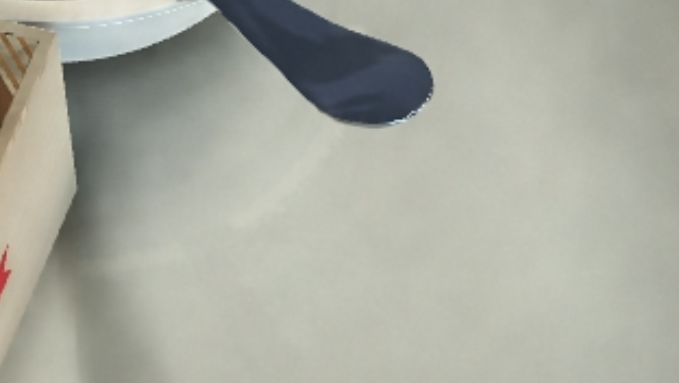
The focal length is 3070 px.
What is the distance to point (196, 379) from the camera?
26.72 inches

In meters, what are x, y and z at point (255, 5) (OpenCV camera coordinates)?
(-0.018, -0.040, 0.653)

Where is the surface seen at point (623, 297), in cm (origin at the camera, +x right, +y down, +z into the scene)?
(6.4, 2.4, 69.4)

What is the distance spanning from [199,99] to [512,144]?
7.4cm

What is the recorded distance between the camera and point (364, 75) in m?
0.620

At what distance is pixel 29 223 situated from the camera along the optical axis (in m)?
0.671

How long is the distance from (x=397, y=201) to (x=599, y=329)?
56 mm

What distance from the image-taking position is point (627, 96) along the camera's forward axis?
0.725 meters

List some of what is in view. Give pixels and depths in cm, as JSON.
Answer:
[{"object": "silver spoon", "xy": [375, 68], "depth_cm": 62.1}]

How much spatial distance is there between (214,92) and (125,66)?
22 mm

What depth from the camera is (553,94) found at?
725 mm

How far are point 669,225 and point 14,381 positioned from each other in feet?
0.505

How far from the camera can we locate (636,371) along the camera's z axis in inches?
26.92

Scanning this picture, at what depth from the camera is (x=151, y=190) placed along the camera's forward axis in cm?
70.6

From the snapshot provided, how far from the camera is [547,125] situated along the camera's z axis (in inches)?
28.34
